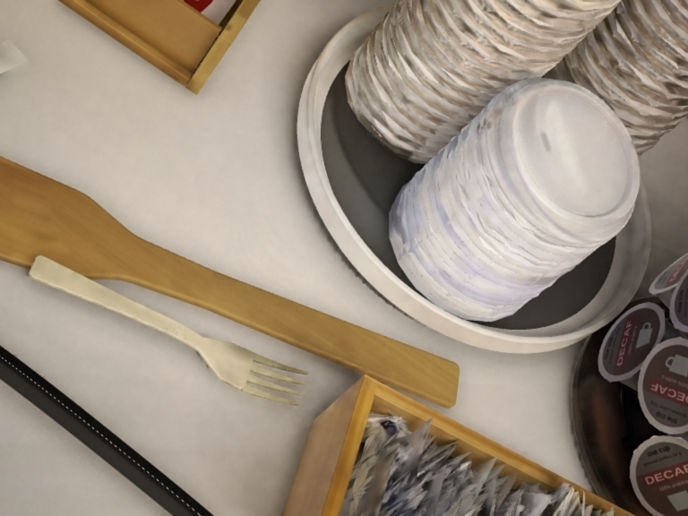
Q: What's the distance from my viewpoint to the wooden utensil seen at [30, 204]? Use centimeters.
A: 75.9 cm
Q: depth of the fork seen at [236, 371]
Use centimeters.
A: 77.1 cm
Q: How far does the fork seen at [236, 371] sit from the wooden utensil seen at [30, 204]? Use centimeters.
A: 13.3 cm
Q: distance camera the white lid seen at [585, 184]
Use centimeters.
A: 78.3 cm
